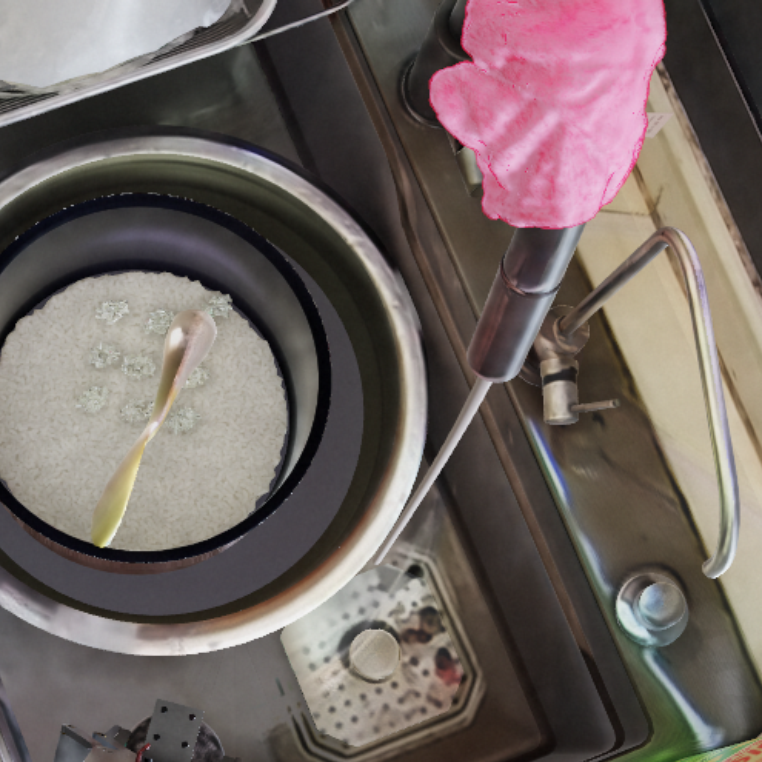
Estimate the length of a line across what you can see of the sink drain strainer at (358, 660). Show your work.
Physical span ≈ 10.7 cm
Edges: (298, 684), (444, 626)
Span in pixels = √((444 - 298)² + (684 - 626)²) = 157 px
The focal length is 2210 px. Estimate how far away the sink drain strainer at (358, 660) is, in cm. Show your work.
Depth = focal length · physical span / span in pixels = 2210 · 10.7 / 157 = 150.6 cm
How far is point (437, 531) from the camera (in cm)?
149.8
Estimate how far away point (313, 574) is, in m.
1.401
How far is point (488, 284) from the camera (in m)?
1.322
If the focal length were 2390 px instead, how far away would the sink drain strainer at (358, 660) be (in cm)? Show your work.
Depth = focal length · physical span / span in pixels = 2390 · 10.7 / 157 = 162.9 cm
